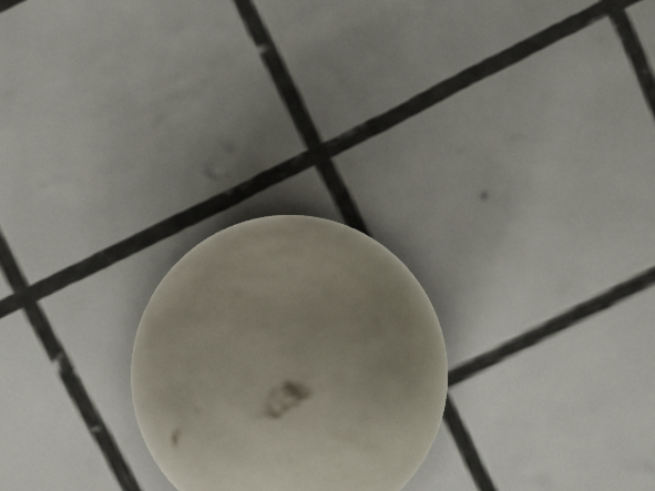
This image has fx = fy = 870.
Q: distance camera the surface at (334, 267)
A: 97mm
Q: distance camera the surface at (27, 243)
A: 125mm
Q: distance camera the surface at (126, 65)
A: 123mm
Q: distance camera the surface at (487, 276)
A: 131mm
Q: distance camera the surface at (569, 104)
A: 129mm
